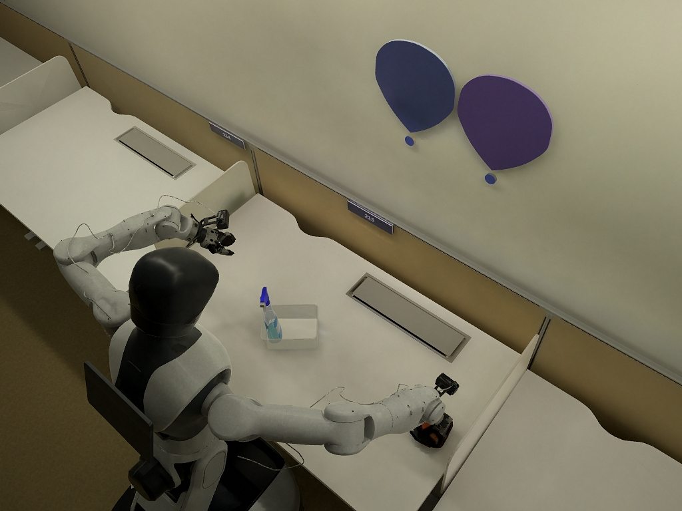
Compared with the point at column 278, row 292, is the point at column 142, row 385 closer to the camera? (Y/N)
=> Y
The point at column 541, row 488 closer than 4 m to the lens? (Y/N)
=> Y
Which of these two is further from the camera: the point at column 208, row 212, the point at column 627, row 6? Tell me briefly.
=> Looks like the point at column 208, row 212.
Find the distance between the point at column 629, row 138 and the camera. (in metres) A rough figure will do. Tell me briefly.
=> 1.4 m, roughly.
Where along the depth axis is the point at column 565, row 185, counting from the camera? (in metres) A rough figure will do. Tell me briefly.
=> Close to 1.6 m.
